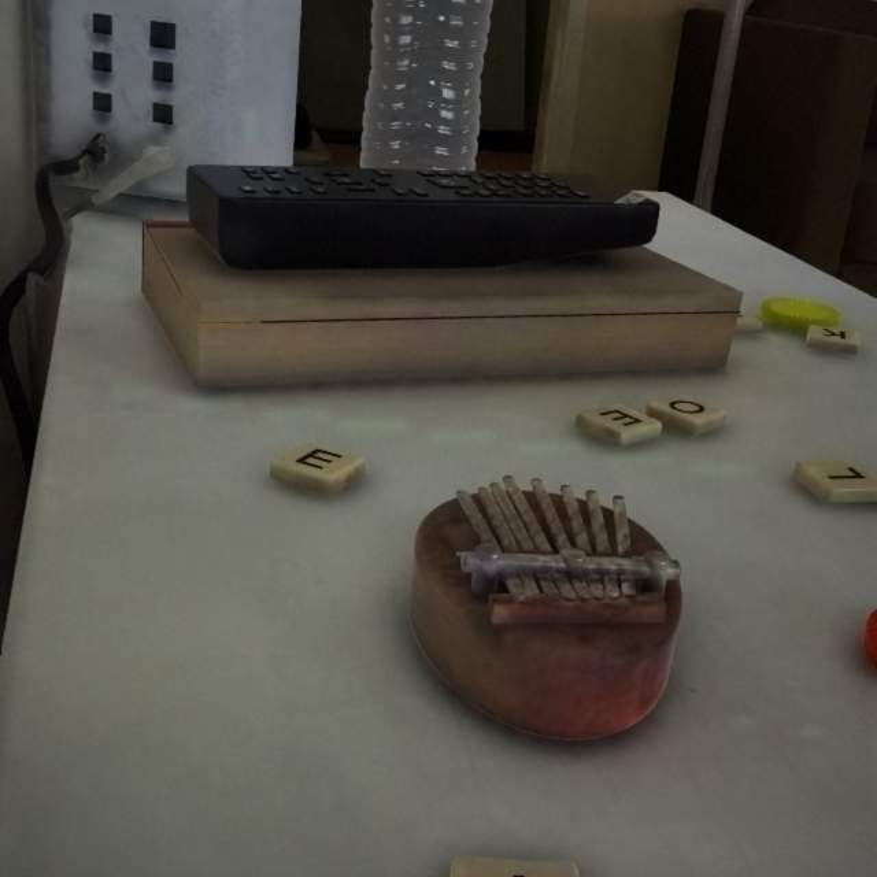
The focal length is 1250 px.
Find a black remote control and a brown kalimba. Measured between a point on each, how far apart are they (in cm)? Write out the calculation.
Black remote control: pixel (461, 215), depth ~ 41.8 cm
Brown kalimba: pixel (600, 644), depth ~ 22.1 cm
Offset in the image plane ~ 11.3 cm
Depth offset = 41.8 - 22.1 = 19.7 cm
Distance = sqrt(offset in the image plane**2 + depth offset**2) = sqrt(11.3**2 + 19.7**2) = 22.7 cm
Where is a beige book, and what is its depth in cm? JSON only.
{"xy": [319, 324], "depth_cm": 38.3}
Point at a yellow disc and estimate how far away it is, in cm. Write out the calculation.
Location: (788, 307)
Edges: (760, 307), (839, 323)
Span in pixels = sqrt((839 - 760)**2 + (323 - 307)**2) = 81 px
Actual span ~ 3.2 cm
Distance from the camera = focal length * actual span / span in pixels = 1250 * 3.2 / 81 = 49.4 cm
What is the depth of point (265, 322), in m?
0.375
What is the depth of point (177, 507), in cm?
30.2
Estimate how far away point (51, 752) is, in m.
0.210
